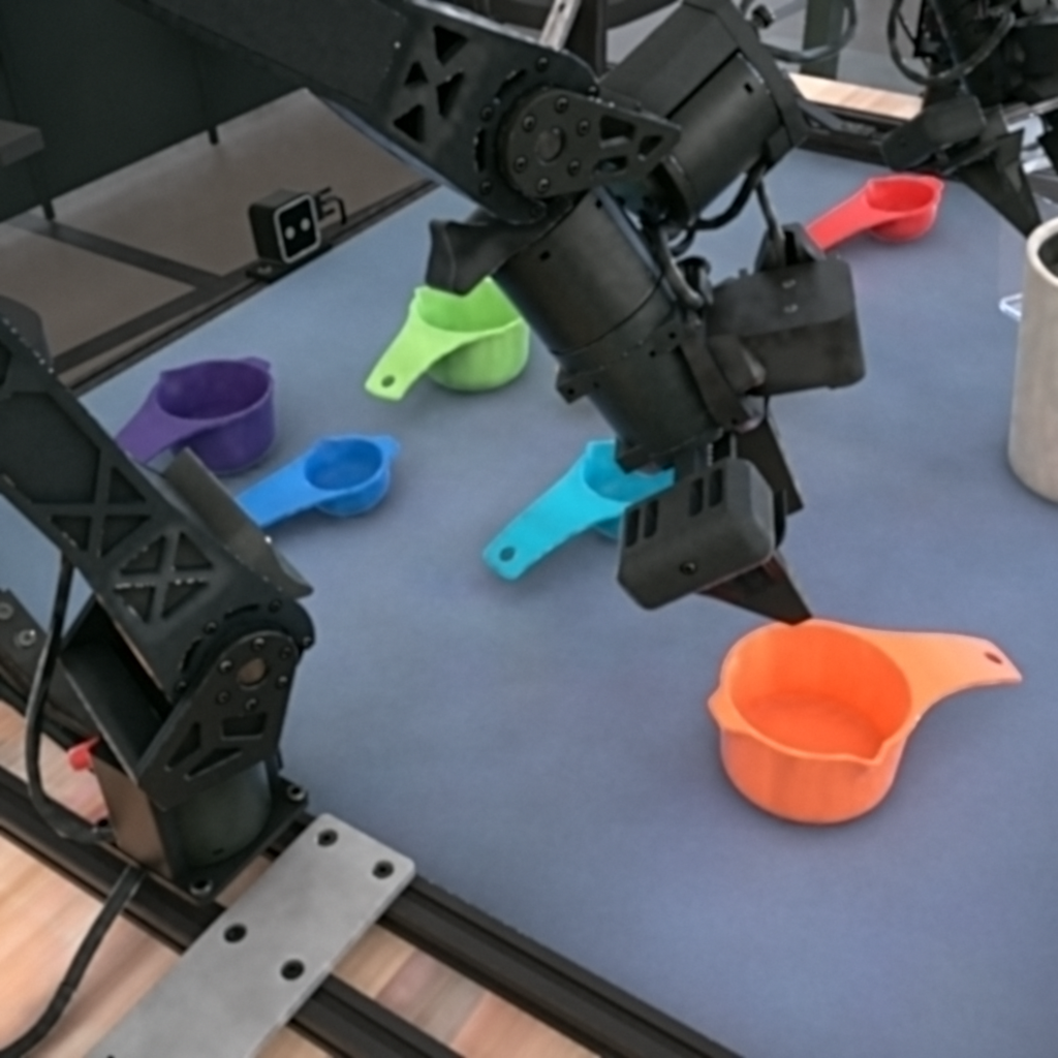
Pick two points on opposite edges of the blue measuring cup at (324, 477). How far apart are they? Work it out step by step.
Physical span ≈ 8.2 cm
Edges: (249, 489), (388, 468)
Apparent span = √((388 − 249)² + (489 − 468)²) = 141 px
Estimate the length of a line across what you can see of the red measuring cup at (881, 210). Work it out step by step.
Physical span ≈ 8.7 cm
Edges: (822, 217), (935, 204)
Apparent span = √((935 − 822)² + (217 − 204)²) = 114 px
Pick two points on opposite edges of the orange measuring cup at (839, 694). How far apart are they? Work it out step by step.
Physical span ≈ 10.8 cm
Edges: (735, 784), (911, 634)
Apparent span = √((911 − 735)² + (784 − 634)²) = 231 px
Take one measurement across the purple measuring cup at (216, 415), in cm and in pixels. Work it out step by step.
Physical span ≈ 8.7 cm
Edges: (128, 421), (275, 412)
Apparent span = √((275 − 128)² + (421 − 412)²) = 147 px
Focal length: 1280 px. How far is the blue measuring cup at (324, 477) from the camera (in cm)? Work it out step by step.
Distance from the camera = focal length × physical span ÷ apparent span = 1280 × 8.2 ÷ 141 = 74.4 cm
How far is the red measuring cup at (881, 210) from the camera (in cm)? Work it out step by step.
Distance from the camera = focal length × physical span ÷ apparent span = 1280 × 8.7 ÷ 114 = 97.7 cm
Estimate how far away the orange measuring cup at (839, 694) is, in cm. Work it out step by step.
Distance from the camera = focal length × physical span ÷ apparent span = 1280 × 10.8 ÷ 231 = 59.8 cm
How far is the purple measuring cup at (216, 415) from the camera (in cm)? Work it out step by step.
Distance from the camera = focal length × physical span ÷ apparent span = 1280 × 8.7 ÷ 147 = 75.8 cm
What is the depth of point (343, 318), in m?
0.944
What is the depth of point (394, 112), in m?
0.395
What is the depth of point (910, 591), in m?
0.692
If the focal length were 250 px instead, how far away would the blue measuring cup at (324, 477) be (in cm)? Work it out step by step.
Distance from the camera = focal length × physical span ÷ apparent span = 250 × 8.2 ÷ 141 = 14.5 cm
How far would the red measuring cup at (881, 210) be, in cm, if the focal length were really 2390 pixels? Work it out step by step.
Distance from the camera = focal length × physical span ÷ apparent span = 2390 × 8.7 ÷ 114 = 182.4 cm
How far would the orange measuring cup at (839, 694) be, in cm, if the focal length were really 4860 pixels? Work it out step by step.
Distance from the camera = focal length × physical span ÷ apparent span = 4860 × 10.8 ÷ 231 = 227.2 cm
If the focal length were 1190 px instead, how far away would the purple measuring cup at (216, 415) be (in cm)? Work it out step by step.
Distance from the camera = focal length × physical span ÷ apparent span = 1190 × 8.7 ÷ 147 = 70.4 cm
